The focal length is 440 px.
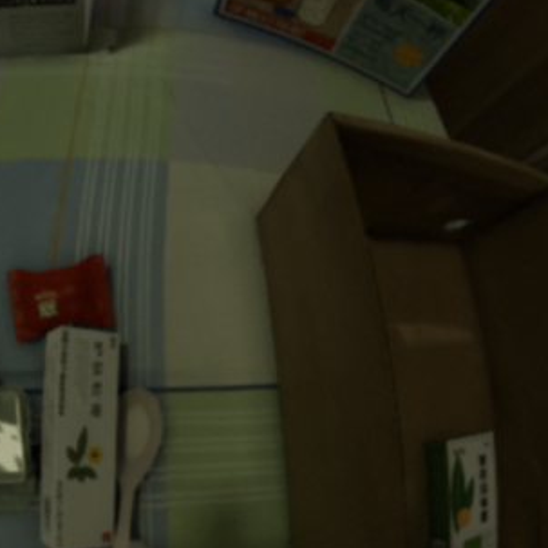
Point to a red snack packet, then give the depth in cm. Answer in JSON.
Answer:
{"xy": [55, 310], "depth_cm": 24.5}

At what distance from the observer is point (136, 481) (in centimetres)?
22.9

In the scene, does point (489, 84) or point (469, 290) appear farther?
point (489, 84)

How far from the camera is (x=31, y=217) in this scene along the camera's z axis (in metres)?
0.276

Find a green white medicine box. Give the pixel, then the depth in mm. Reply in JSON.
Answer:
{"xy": [454, 487], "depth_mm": 283}

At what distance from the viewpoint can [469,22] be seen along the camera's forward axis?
1.215ft

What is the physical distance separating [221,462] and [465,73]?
682 mm

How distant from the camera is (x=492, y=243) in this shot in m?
0.370

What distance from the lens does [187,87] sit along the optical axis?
36.8 centimetres

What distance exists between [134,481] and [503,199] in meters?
0.343

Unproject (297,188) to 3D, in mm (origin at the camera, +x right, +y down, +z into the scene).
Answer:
(15, -51, 263)

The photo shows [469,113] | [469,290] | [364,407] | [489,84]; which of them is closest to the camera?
[364,407]

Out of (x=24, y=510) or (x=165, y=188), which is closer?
(x=24, y=510)

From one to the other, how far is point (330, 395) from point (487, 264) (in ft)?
0.782

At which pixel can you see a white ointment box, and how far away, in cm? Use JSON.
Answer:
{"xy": [82, 434], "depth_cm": 20.8}

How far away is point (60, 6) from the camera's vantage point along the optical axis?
291 millimetres

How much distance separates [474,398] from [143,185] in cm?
31.8

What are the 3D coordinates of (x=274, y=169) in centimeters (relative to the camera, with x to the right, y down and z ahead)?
(0.3, -8.6, 36.2)

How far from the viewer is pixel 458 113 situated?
728mm

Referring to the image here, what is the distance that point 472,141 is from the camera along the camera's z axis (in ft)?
2.643
